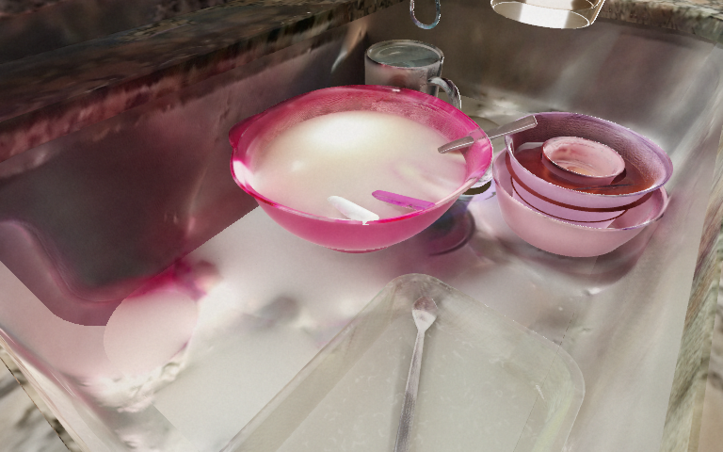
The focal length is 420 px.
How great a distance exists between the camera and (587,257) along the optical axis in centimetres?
32.9

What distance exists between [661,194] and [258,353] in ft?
1.050

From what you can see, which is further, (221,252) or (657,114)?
(657,114)

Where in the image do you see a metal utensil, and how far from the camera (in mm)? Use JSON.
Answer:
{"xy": [412, 387], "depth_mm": 242}

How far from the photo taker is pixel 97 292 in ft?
0.969

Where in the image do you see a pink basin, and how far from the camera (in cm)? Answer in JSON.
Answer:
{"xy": [366, 157], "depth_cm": 33.5}

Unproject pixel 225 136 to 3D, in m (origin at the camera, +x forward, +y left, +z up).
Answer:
(0.348, 0.114, 0.075)

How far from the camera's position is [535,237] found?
1.061 feet

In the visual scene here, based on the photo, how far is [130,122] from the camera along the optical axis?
0.926 ft

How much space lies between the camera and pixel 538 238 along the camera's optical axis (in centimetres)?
32.2

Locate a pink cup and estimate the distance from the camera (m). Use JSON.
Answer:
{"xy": [592, 169], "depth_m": 0.360}

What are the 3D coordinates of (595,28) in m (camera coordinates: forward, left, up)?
(0.446, -0.250, 0.211)

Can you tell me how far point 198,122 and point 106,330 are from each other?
0.532ft

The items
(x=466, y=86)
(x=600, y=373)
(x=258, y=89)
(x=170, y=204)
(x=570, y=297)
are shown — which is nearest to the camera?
(x=600, y=373)

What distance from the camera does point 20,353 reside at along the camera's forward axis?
18.2 centimetres

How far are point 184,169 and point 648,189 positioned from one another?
338 mm

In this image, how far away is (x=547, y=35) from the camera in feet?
1.561

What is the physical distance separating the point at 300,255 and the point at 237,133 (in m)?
0.110

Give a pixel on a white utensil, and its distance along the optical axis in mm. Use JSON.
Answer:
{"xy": [351, 213], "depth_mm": 263}

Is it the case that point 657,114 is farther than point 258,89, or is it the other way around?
point 657,114

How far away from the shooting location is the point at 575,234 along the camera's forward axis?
11.81 inches
